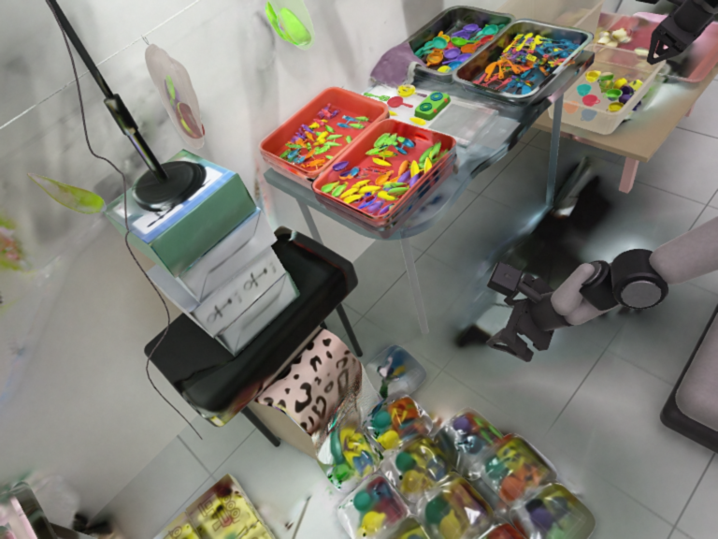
Estimate how far from the lens the red tray @ (366, 104) is.
about 1.22 m
distance from camera to the black stool @ (324, 276)?
about 1.13 m
Where along the depth axis is the cardboard box @ (185, 235), counting from the camera?
about 0.85 m
Tell me the distance between the camera and the packed toy bag @ (525, 470).
about 1.15 m
Please determine how far apart the red tray @ (366, 104) and the packed toy bag @ (525, 470) are.
about 0.91 m
Is point (359, 171) nearer to the camera than point (485, 13), or the other way round?
point (359, 171)
